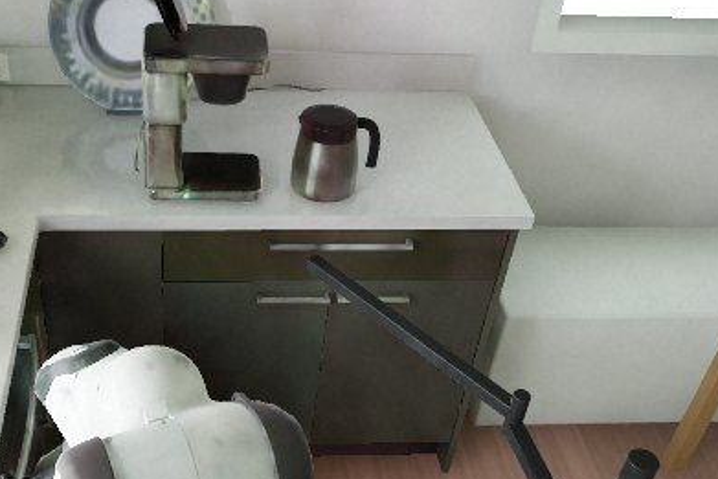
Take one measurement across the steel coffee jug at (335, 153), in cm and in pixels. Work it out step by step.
Physical size ≈ 21.7 cm
Endpoints: (329, 203), (342, 106)
Size in pixels = sqrt((342 - 329)^2 + (203 - 106)^2) = 98 px
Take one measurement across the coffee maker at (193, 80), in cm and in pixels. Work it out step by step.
Physical size ≈ 22.7 cm
Endpoints: (141, 80), (249, 82)
Size in pixels = sqrt((249 - 141)^2 + (82 - 80)^2) = 108 px
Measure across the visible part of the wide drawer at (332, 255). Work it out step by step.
Physical size ≈ 79.8 cm
Endpoints: (163, 255), (500, 255)
Size in pixels = 500 - 163 = 337 px
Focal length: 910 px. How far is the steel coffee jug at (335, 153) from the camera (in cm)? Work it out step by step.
Distance = focal length * physical size / size in pixels = 910 * 21.7 / 98 = 201.5 cm
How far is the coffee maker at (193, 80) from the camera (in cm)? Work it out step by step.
Distance = focal length * physical size / size in pixels = 910 * 22.7 / 108 = 191.3 cm
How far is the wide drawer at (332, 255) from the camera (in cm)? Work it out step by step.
Distance = focal length * physical size / size in pixels = 910 * 79.8 / 337 = 215.5 cm
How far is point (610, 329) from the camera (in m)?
2.590
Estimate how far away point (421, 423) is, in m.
2.521
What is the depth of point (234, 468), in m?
0.717
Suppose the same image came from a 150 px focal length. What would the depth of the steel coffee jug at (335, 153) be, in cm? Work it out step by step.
Distance = focal length * physical size / size in pixels = 150 * 21.7 / 98 = 33.2 cm
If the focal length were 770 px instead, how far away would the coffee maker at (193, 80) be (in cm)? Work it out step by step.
Distance = focal length * physical size / size in pixels = 770 * 22.7 / 108 = 161.8 cm
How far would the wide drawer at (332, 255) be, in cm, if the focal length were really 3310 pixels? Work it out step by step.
Distance = focal length * physical size / size in pixels = 3310 * 79.8 / 337 = 783.8 cm
